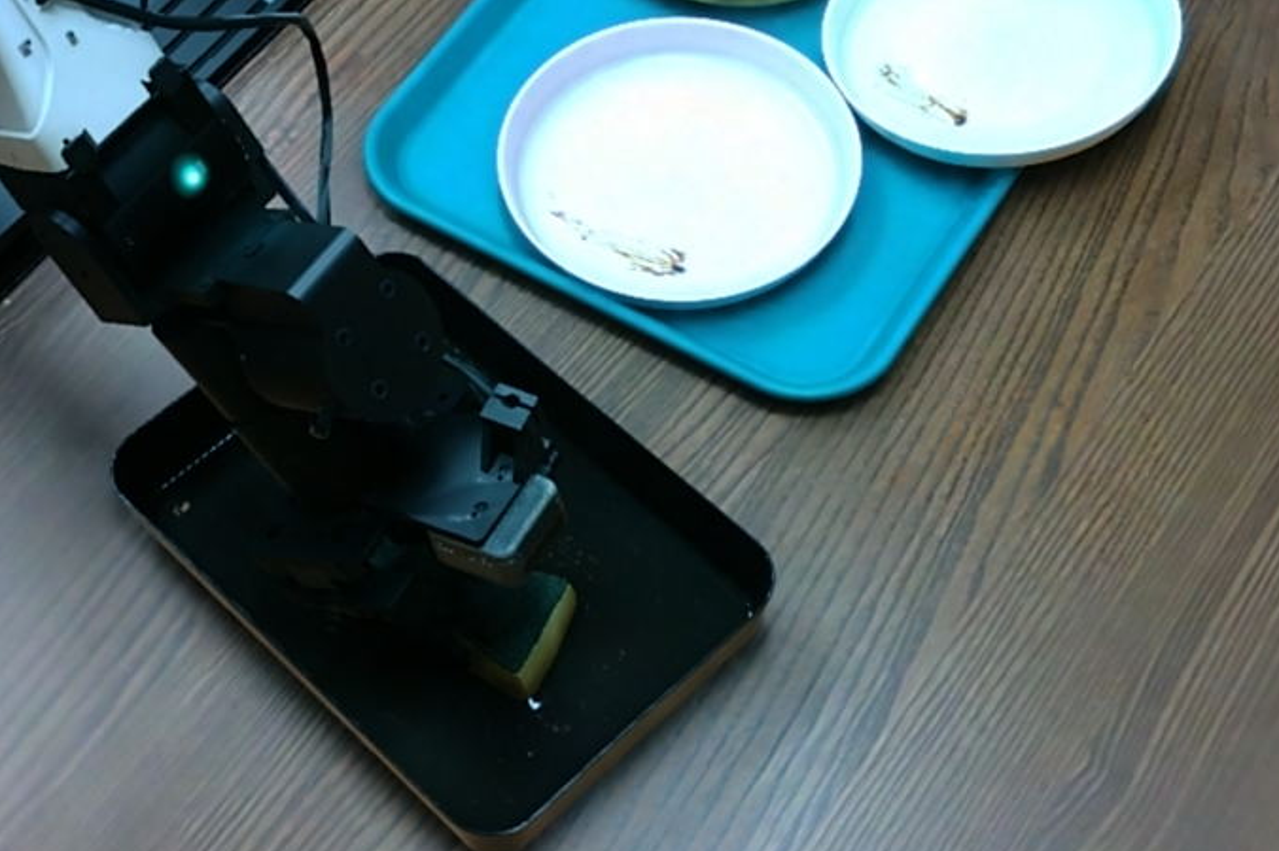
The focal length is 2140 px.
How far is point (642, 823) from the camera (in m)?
0.926
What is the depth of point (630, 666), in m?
0.957
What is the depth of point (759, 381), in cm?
102.3
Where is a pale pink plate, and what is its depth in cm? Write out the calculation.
Position in the image: (736, 167)
Endpoints: (497, 164), (860, 164)
Size in the image = 860 - 497 = 363 px
Actual size ≈ 18.5 cm
Distance = focal length · actual size / size in the image = 2140 · 18.5 / 363 = 109.1 cm
